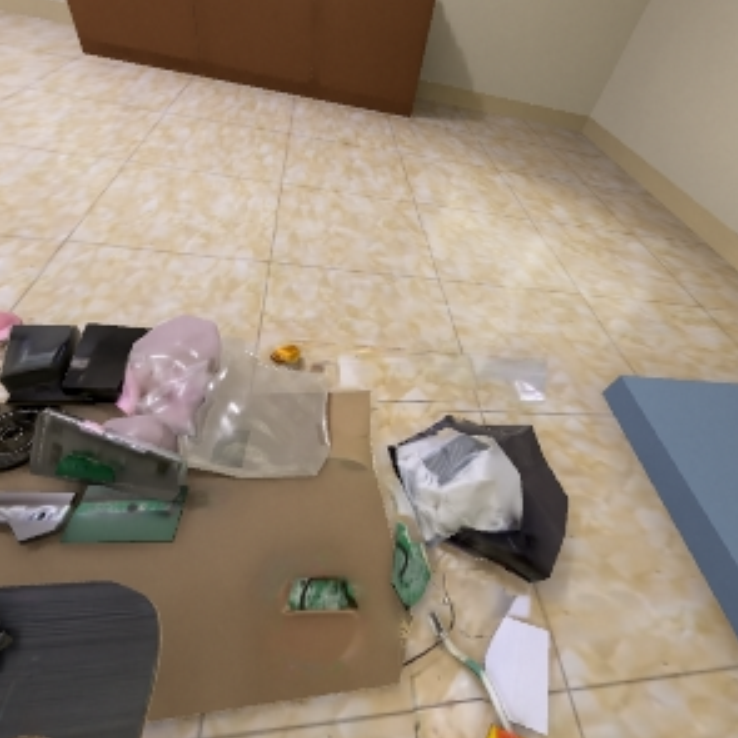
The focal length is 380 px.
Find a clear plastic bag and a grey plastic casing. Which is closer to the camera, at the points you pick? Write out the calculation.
Clear plastic bag: at (236, 431), depth ≈ 65.5 cm
Grey plastic casing: at (56, 449), depth ≈ 57.4 cm
Compare the depths: 57.4 < 65.5
Closer: grey plastic casing
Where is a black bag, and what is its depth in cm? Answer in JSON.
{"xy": [526, 549], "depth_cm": 61.4}
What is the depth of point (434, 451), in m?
0.670
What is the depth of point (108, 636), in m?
0.287
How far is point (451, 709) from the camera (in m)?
0.500
